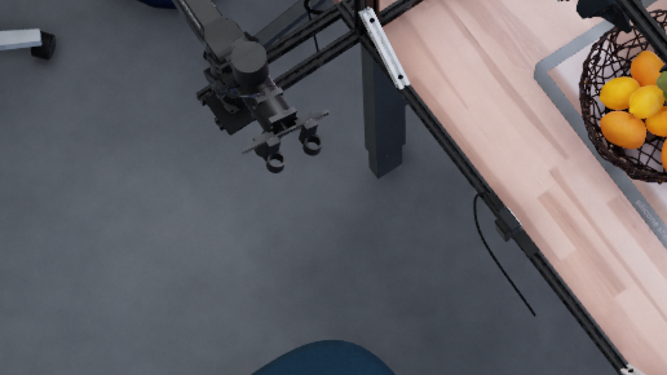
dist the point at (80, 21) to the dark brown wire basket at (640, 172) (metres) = 1.6
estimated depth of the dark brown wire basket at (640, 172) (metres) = 4.5
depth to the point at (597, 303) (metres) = 4.5
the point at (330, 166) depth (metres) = 5.5
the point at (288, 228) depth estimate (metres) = 5.4
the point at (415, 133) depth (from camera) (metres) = 5.5
